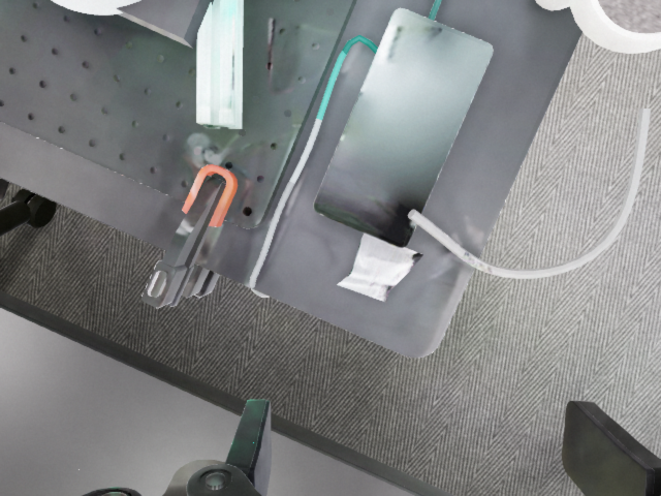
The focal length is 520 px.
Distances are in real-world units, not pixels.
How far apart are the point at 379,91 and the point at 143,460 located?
350 millimetres

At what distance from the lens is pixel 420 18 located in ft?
1.141

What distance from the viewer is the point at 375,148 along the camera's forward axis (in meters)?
0.356

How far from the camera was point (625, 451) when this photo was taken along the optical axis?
0.123 metres

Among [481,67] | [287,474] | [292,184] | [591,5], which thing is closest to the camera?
[591,5]

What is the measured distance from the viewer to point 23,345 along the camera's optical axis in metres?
0.436

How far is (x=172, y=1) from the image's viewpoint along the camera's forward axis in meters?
0.332

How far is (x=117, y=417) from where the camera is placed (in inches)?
17.08

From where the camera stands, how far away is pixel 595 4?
9.48 inches

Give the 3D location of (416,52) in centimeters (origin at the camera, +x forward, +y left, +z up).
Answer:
(34.9, -5.8, 13.1)

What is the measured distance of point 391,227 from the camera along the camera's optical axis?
358 mm

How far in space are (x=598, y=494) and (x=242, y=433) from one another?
92 mm

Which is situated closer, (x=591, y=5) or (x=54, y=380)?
(x=591, y=5)

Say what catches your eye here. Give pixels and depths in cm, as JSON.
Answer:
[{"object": "small crumpled wrapper", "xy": [370, 260], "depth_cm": 38.2}]

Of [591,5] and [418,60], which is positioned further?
[418,60]

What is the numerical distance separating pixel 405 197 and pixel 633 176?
0.528ft

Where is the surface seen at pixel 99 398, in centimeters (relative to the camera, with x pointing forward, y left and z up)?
(43.4, 19.2, -12.5)

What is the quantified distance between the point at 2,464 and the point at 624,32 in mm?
543
